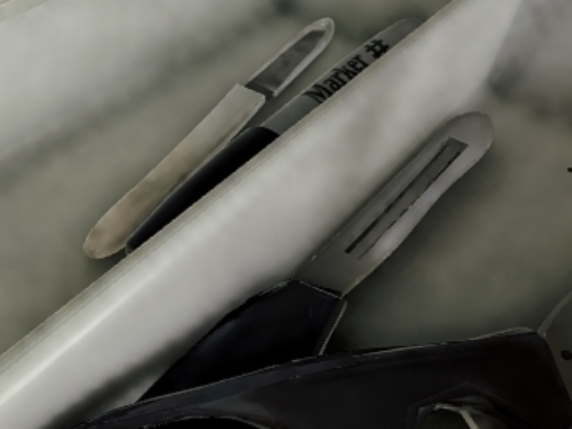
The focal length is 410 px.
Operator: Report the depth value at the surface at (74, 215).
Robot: 11.5cm
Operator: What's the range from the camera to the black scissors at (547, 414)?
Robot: 8.1cm
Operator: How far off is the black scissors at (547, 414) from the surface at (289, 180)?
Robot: 5.9cm
